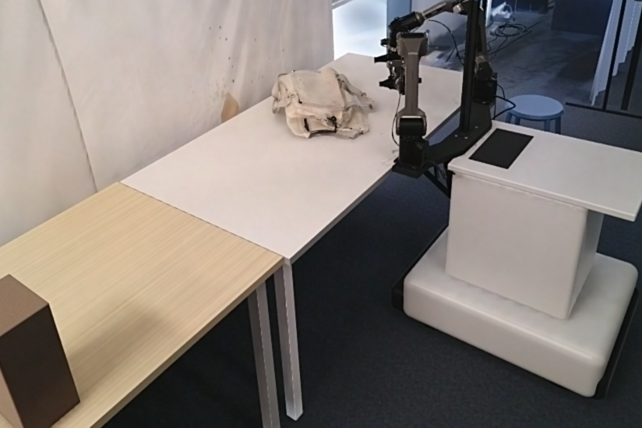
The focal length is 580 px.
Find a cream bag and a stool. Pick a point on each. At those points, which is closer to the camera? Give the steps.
Cream bag: at (312, 110), depth: about 218.6 cm
Stool: at (523, 110), depth: about 295.5 cm
Compare the depths: 218.6 < 295.5
Answer: cream bag
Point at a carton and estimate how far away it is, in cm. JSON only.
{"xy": [2, 340], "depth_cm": 104.6}
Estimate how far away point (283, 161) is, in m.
2.065
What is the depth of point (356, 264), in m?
2.674
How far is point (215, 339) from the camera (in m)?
2.340
